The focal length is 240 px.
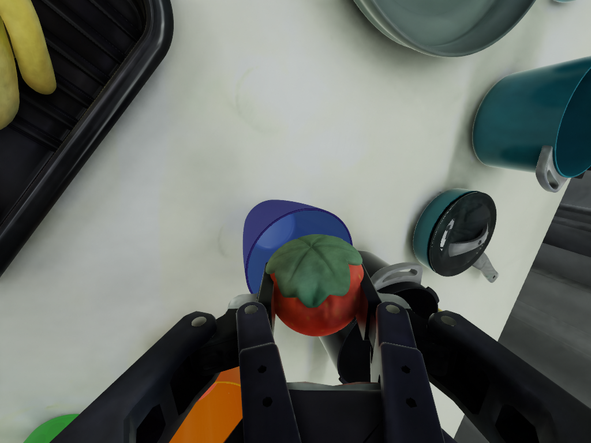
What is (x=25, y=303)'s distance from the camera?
17.7 cm

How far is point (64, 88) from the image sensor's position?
0.15 m

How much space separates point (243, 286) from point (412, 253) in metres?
0.23

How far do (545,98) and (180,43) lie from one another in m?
0.32

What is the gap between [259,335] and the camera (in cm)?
8.2

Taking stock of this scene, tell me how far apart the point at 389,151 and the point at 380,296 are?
7.53 inches

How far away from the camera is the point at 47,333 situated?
0.19 meters

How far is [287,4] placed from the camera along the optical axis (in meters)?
0.18

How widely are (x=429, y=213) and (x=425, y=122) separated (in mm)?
103

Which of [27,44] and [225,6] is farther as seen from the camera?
[225,6]

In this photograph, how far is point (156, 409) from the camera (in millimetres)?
72

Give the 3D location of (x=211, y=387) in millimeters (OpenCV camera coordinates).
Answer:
(-70, 139, 200)

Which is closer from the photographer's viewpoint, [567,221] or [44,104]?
[44,104]

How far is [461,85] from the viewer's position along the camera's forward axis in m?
0.26

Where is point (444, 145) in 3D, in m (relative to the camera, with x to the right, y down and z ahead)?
(0.174, -0.089, 0.280)

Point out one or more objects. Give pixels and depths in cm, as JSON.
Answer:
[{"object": "teal pan", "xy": [460, 247], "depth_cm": 28.4}, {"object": "red fruit", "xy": [301, 301], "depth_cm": 10.5}, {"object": "teal pot", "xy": [507, 129], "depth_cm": 25.1}]

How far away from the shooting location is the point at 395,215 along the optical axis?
28.7cm

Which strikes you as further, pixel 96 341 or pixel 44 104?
pixel 96 341
